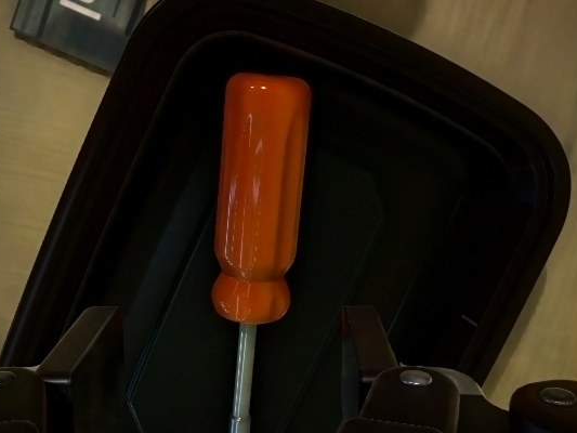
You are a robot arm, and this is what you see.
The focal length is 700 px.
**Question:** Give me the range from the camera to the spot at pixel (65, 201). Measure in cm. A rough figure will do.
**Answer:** approx. 22 cm

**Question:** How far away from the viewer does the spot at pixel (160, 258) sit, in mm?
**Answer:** approx. 268 mm

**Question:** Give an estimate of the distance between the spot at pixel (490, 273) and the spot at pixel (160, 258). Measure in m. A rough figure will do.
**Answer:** approx. 0.12 m

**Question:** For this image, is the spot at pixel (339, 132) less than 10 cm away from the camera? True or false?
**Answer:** false

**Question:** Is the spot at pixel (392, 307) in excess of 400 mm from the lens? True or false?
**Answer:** false

